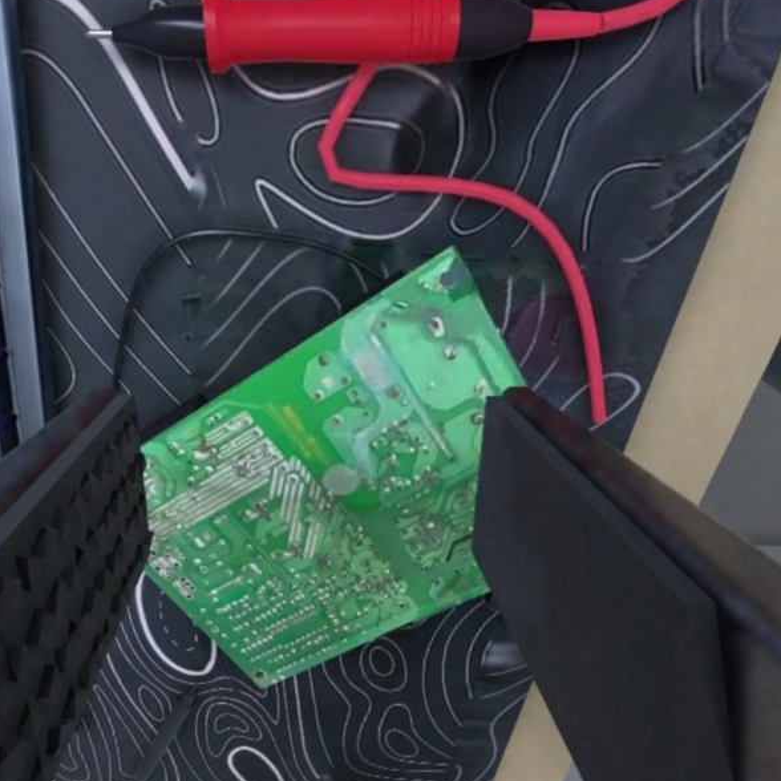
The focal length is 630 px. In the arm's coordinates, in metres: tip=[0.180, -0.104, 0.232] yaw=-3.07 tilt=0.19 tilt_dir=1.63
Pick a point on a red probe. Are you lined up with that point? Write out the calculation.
Red probe: at (441, 31)
Going straight down, the gripper lands at: (306, 235)
Gap right in the picture ~ 0.036 m
Gap up in the picture ~ 0.057 m
Picture right, in the arm's axes = (cos(yaw), sin(yaw)) = (cos(-3.07), sin(-3.07)) = (-0.997, -0.072)
Picture up, in the arm's axes = (-sin(yaw), cos(yaw)) = (0.072, -0.997)
Move = gap right * picture right + gap up * picture up = 0.036 * (-0.997, -0.072) + 0.057 * (0.072, -0.997) = (-0.032, -0.059) m
New position = tip + move = (0.180, -0.104) + (-0.032, -0.059) = (0.148, -0.163) m
Length of the move = sqrt((-0.032)**2 + (-0.059)**2) = 0.067 m
Lined up (within 0.02 m)? 0.067 >= 0.02, so no
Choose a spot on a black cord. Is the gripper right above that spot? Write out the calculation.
Black cord: at (164, 250)
Going straight down, the gripper lands at: (306, 235)
Gap right in the picture ~ -0.046 m
Gap up in the picture ~ -0.004 m
Picture right, in the arm's axes = (cos(yaw), sin(yaw)) = (cos(-3.07), sin(-3.07)) = (-0.997, -0.072)
Picture up, in the arm's axes = (-sin(yaw), cos(yaw)) = (0.072, -0.997)
Move = gap right * picture right + gap up * picture up = -0.046 * (-0.997, -0.072) + (-0.004) * (0.072, -0.997) = (0.046, 0.007) m
New position = tip + move = (0.180, -0.104) + (0.046, 0.007) = (0.226, -0.097) m
Length of the move = sqrt(0.046**2 + 0.007**2) = 0.047 m
Lined up (within 0.02 m)? 0.047 >= 0.02, so no
